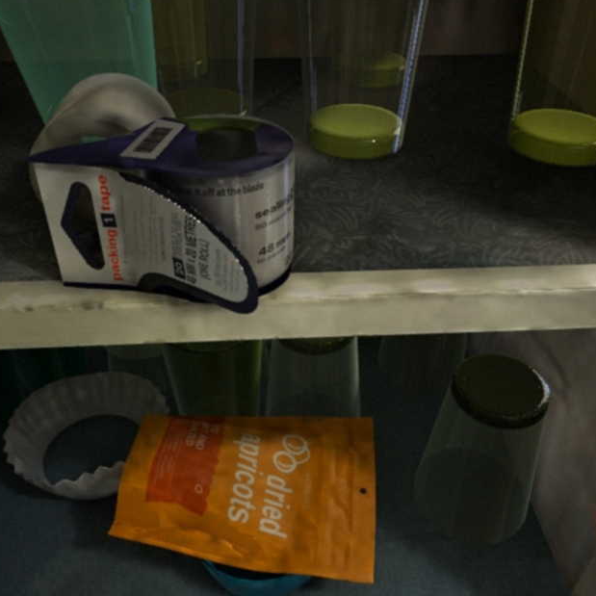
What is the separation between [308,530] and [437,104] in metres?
0.302

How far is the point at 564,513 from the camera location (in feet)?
1.507

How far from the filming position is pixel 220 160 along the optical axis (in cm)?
25.5

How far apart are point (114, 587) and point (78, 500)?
8.7 cm

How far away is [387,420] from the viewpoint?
1.899 ft

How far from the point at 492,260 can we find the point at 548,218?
0.164ft

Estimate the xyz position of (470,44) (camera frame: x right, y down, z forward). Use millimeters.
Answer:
(137, -201, 487)

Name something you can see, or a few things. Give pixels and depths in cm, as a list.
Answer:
- white paper coffee filter (40, 422): 55.2 cm
- tape roll box (212, 206): 21.2 cm
- drinking glass (486, 409): 41.7 cm
- orange sachet (185, 481): 42.8 cm

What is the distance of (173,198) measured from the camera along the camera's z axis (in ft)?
0.665

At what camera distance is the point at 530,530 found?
1.613 feet

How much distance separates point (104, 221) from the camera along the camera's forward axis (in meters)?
0.226

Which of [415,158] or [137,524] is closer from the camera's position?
[415,158]

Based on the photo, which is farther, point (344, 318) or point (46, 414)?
point (46, 414)

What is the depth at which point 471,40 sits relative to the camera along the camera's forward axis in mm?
485

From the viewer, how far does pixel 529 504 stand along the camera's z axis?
51.0cm

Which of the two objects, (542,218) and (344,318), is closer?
(344,318)

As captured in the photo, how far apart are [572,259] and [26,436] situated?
18.46 inches

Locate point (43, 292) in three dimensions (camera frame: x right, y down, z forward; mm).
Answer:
(-100, -2, 241)
